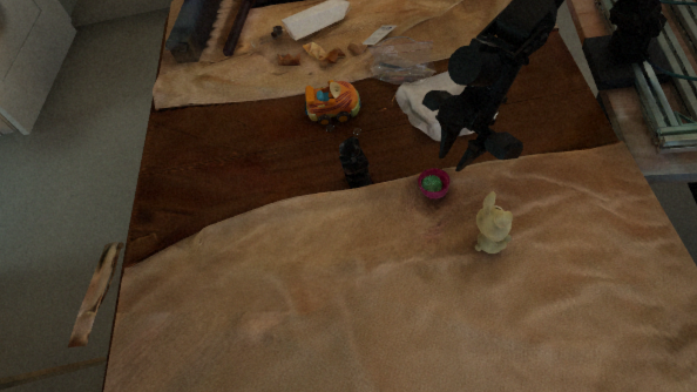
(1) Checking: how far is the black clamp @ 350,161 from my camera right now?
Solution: 96.1 cm
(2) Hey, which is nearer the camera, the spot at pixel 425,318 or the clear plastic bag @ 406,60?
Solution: the spot at pixel 425,318
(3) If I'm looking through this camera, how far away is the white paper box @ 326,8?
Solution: 125.2 cm
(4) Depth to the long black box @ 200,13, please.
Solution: 133.4 cm
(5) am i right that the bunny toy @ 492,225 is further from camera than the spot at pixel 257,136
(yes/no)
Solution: no
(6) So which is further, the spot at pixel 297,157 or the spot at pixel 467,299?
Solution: the spot at pixel 297,157
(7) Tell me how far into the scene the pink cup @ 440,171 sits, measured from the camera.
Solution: 95.6 cm
